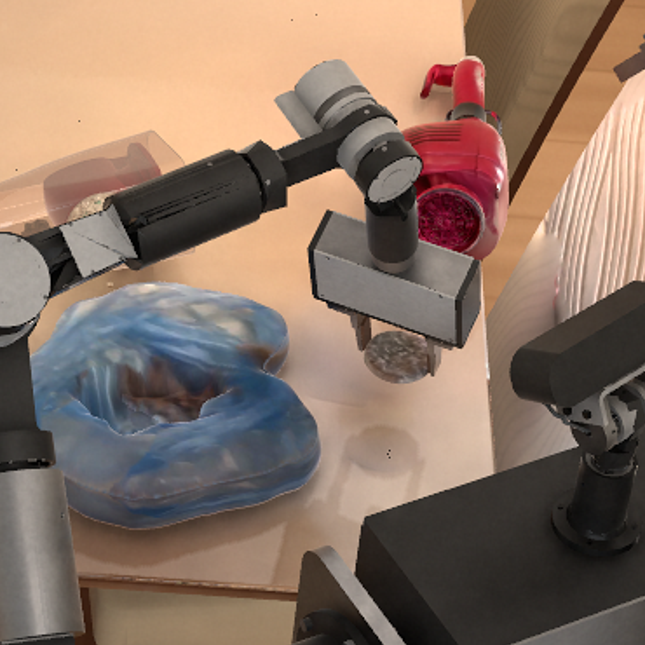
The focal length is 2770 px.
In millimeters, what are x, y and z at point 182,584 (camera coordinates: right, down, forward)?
(-119, 222, 2348)

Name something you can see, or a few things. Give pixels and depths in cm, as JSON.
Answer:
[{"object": "mottled gray disc", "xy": [396, 361], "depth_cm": 248.5}, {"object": "blue plastic bag", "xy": [108, 482], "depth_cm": 235.9}]

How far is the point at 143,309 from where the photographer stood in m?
2.550

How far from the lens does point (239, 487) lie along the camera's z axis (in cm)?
239.2

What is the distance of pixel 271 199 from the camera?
7.198ft

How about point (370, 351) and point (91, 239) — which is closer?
point (91, 239)

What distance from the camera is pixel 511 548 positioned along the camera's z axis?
2.121 meters

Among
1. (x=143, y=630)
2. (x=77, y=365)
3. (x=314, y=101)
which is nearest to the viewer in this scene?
(x=314, y=101)

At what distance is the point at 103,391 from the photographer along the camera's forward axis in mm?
2478

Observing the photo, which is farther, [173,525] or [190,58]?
[190,58]

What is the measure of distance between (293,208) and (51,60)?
1.105 feet

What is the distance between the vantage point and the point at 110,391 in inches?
98.03

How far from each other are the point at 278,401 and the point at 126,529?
0.184 m

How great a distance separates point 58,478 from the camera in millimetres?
2129

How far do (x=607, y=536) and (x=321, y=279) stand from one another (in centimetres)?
39.8

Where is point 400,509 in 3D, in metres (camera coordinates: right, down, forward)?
(0.060, 0.145, 2.141)

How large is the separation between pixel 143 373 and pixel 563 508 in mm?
508

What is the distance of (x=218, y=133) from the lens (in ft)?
9.261
